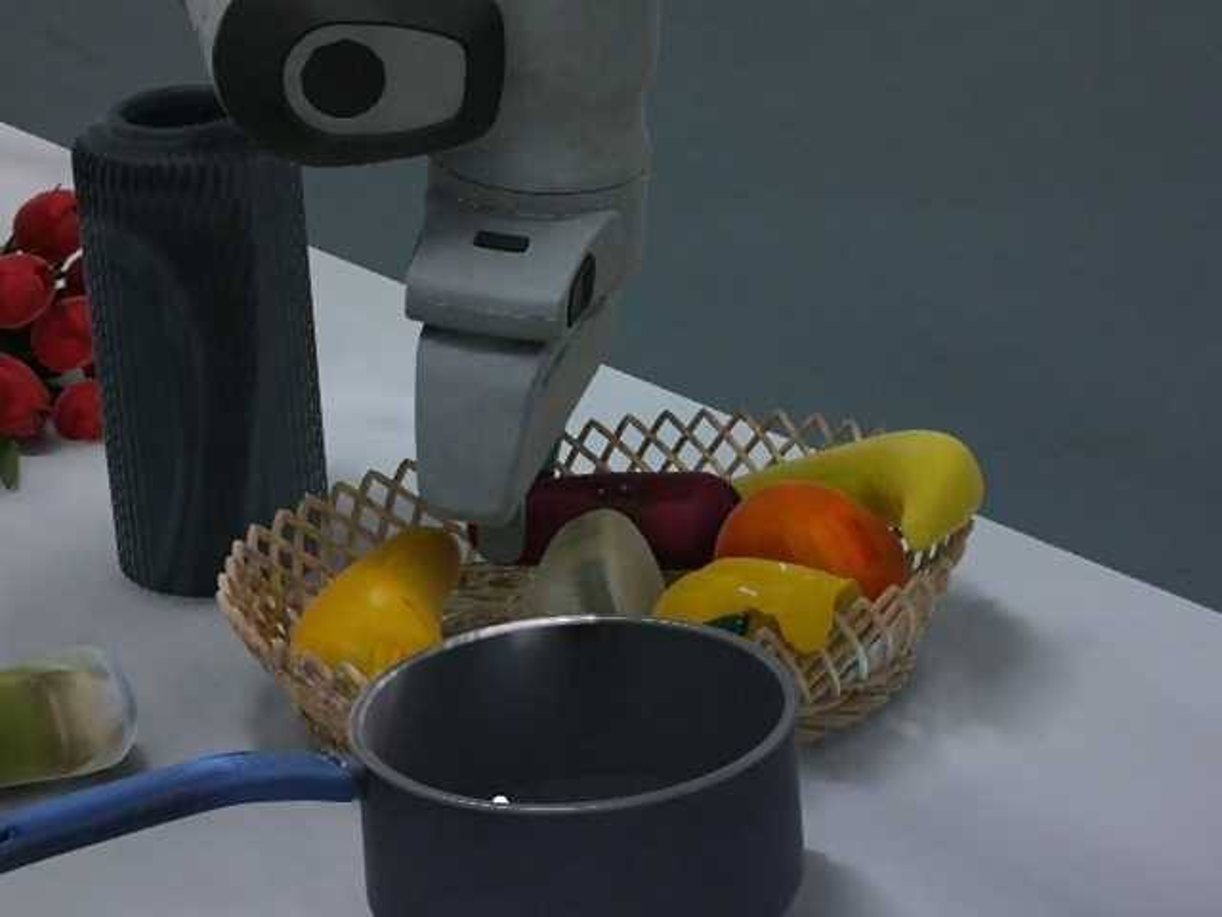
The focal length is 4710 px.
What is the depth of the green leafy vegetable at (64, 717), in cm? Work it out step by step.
Real size ~ 4.8 cm
Edge pixels: (55, 653), (73, 775)
Size in pixels = sqrt((73 - 55)**2 + (775 - 653)**2) = 123 px
Depth = focal length * real size / size in pixels = 4710 * 4.8 / 123 = 183.8 cm
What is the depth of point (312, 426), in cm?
202.2
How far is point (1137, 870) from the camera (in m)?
1.744
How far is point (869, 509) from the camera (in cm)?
191.6
